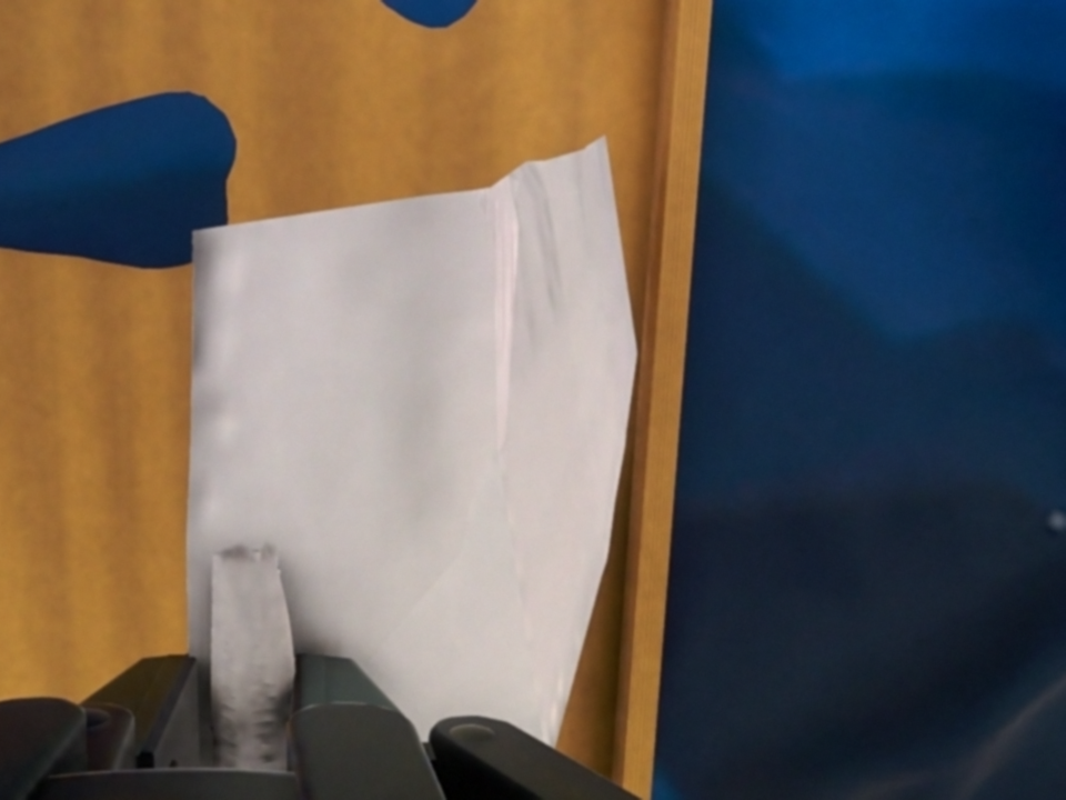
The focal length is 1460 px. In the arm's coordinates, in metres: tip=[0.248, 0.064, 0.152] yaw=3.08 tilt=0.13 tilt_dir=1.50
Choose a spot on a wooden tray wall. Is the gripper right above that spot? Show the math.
Wooden tray wall: pixel (691, 25)
Going straight down, the gripper lands at: (306, 341)
Error right in the picture ≈ 0.097 m
Error up in the picture ≈ 0.085 m
Picture right, in the arm's axes = (cos(yaw), sin(yaw)) = (cos(3.08), sin(3.08)) = (-0.998, 0.062)
Picture up, in the arm's axes = (-sin(yaw), cos(yaw)) = (-0.062, -0.998)
Move = error right · picture right + error up · picture up = 0.097 · (-0.998, 0.062) + 0.085 · (-0.062, -0.998) = (-0.102, -0.079) m
New position = tip + move = (0.248, 0.064) + (-0.102, -0.079) = (0.146, -0.015) m
Distance to move = √((-0.102)² + (-0.079)²) = 0.129 m
Lined up (within 0.02 m)? 0.129 ≥ 0.02, so no
